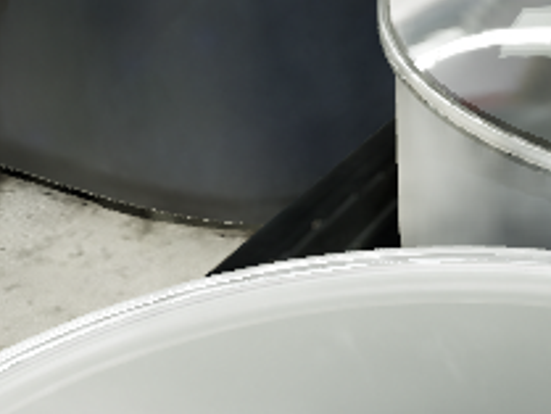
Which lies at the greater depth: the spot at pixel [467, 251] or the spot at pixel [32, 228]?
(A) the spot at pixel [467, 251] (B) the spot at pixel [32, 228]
B
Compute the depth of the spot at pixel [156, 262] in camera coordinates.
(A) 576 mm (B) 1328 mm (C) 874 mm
A
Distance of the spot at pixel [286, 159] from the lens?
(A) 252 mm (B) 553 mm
B
